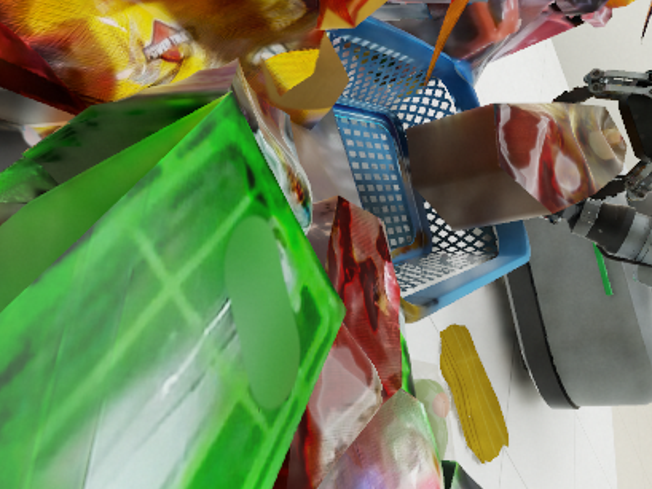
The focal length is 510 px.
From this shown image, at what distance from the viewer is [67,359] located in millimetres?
86

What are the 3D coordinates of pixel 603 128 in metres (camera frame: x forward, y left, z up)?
(0.588, -0.314, 0.134)

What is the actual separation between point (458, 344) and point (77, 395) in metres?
0.803

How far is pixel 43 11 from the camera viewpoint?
0.267 metres

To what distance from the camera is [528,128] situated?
1.233 ft

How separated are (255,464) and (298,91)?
275 mm

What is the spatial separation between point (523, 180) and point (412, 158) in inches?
4.39

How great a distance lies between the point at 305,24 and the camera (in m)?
0.303

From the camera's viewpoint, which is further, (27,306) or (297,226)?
(297,226)

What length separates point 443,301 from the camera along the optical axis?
1.519 ft

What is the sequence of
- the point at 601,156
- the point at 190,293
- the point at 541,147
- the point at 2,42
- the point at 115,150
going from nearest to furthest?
the point at 190,293, the point at 115,150, the point at 2,42, the point at 541,147, the point at 601,156

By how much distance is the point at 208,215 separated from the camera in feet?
0.383

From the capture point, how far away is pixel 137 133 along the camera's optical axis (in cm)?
15.6

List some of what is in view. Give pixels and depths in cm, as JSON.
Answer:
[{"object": "blue plastic basket", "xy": [392, 42], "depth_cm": 59.6}]

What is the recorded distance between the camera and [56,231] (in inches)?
4.20

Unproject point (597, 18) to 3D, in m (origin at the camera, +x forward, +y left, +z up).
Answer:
(0.688, -0.364, 0.307)

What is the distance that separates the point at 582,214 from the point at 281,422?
67.9 centimetres

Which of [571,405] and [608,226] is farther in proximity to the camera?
[571,405]
